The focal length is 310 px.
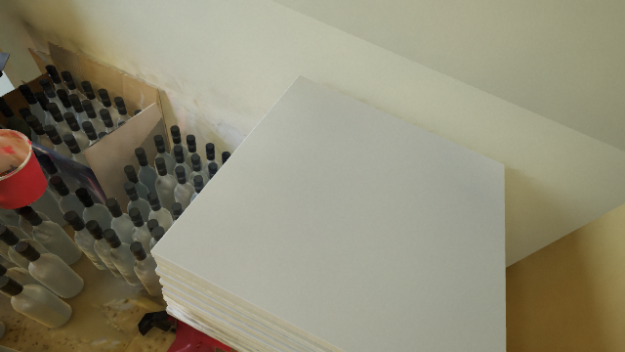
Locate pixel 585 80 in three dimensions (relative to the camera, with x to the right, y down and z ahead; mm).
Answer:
(554, -193, 634)

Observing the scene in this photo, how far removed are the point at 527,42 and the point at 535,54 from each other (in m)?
0.03

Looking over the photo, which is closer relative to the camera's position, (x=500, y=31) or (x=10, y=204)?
(x=500, y=31)

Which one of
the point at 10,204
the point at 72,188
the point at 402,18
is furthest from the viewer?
the point at 72,188

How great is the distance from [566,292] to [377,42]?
0.84 m

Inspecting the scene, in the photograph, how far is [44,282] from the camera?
0.94 meters

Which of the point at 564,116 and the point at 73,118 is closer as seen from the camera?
the point at 564,116

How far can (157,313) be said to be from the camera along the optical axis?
1056 millimetres

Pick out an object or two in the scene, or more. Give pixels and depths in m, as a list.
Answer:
- bottle [61, 276]: 0.959 m

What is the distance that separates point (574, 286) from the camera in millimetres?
834

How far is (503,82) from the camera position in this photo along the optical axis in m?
0.70

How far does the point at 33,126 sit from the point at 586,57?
1555 millimetres

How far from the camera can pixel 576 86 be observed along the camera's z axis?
0.65 metres

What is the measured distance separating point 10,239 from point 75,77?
0.70 meters

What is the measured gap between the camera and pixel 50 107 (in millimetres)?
1098

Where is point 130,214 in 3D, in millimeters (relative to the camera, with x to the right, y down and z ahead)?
(-538, 114, 923)

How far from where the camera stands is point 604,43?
0.58m

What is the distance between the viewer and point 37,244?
0.95m
